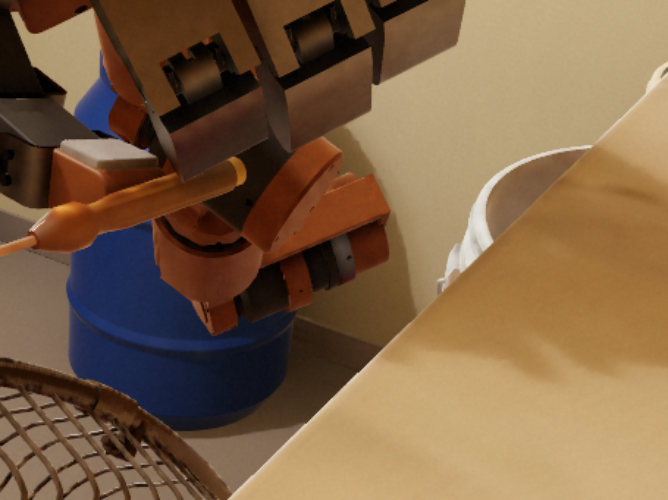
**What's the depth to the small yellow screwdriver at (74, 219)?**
358 mm

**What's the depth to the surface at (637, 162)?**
424 mm

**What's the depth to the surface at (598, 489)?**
258 mm

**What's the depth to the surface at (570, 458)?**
267 mm

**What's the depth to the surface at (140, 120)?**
646 mm

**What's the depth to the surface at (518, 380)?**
292 mm

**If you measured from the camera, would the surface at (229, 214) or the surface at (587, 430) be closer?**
the surface at (587, 430)

